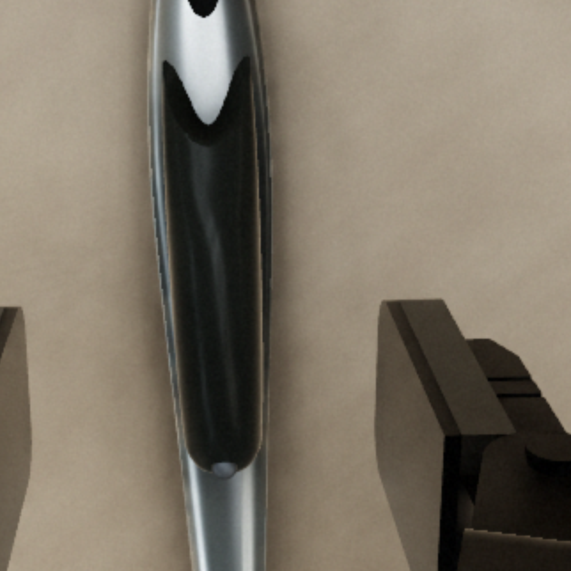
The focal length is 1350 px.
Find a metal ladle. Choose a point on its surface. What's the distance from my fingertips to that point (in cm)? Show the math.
Where the fingertips would meet: pixel (203, 397), depth ≈ 15.5 cm
Metal ladle: pixel (217, 339), depth ≈ 22.1 cm
Forward = object depth - fingertip depth = 22.1 - 15.5 = 6.6 cm
Right of the fingertips ≈ 0.2 cm
Down from the fingertips ≈ -0.2 cm
Distance = √(forward² + right² + down²) = √(6.6² + 0.2² + (-0.2)²) = 6.6 cm
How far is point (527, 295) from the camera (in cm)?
23.9
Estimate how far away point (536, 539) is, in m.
0.09
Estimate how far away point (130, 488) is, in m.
0.25
